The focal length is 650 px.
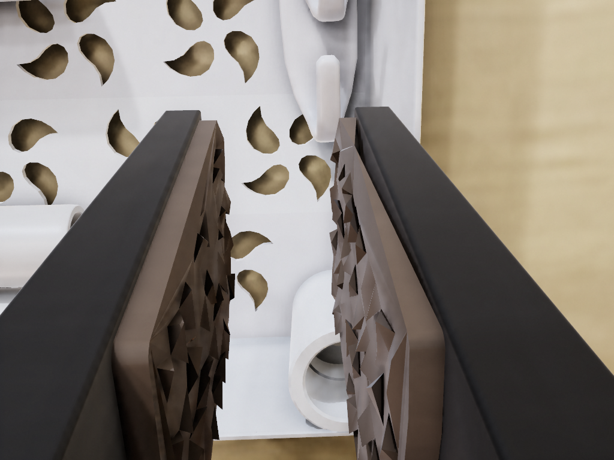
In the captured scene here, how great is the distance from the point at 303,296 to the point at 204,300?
8.5 centimetres

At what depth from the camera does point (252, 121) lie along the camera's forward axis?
5.53 inches

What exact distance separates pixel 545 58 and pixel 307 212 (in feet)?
0.20

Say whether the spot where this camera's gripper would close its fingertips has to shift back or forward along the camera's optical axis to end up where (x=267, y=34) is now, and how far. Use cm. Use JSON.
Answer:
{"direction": "forward", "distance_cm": 5.0}

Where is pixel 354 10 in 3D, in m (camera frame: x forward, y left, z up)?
(0.124, -0.009, 0.042)

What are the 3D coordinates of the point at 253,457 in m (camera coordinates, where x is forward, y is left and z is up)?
(0.165, 0.013, -0.058)

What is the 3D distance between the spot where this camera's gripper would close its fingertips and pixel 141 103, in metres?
0.07

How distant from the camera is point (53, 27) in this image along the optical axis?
12.8 cm

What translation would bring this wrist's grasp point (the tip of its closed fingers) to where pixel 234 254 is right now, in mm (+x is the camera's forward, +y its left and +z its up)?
(69, 13, -7)

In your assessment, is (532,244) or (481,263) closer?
(481,263)

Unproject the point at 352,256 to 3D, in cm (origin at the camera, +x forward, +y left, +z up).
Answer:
(6.1, -0.4, -0.2)

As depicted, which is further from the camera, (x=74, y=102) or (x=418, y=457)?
(x=74, y=102)

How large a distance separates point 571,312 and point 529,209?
29 mm

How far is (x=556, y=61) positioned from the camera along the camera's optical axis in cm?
14.0

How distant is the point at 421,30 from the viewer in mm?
100

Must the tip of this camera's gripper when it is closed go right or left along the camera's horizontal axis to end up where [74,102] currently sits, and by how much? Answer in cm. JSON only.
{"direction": "left", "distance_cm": 4.4}

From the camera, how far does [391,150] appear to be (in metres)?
0.06

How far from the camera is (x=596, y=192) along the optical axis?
14.9 cm

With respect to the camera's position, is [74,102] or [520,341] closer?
[520,341]

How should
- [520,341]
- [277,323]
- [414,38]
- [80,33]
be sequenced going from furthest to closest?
[277,323], [80,33], [414,38], [520,341]

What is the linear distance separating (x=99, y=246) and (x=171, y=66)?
10.0cm

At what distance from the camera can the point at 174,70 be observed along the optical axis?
13.6cm

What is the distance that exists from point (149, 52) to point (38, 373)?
109 mm

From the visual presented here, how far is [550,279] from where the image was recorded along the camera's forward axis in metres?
0.15

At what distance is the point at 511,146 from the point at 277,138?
52 millimetres

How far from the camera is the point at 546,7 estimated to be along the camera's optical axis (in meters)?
0.14

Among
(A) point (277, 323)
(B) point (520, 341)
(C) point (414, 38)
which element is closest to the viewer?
(B) point (520, 341)
